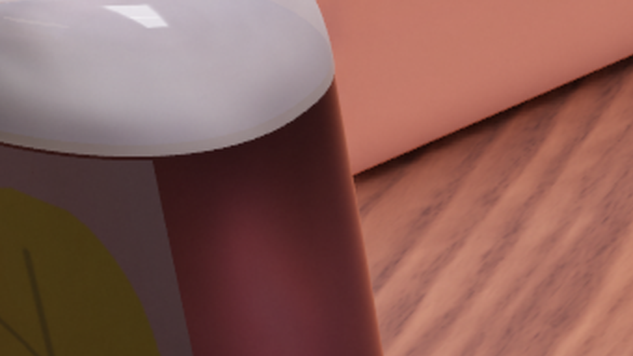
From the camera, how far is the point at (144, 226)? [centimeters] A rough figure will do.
37 centimeters

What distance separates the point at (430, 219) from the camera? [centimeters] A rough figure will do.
51 centimeters

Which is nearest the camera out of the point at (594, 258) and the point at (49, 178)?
the point at (49, 178)

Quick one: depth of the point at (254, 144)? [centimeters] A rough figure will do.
36 centimeters

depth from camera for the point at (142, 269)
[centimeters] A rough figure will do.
37 centimeters

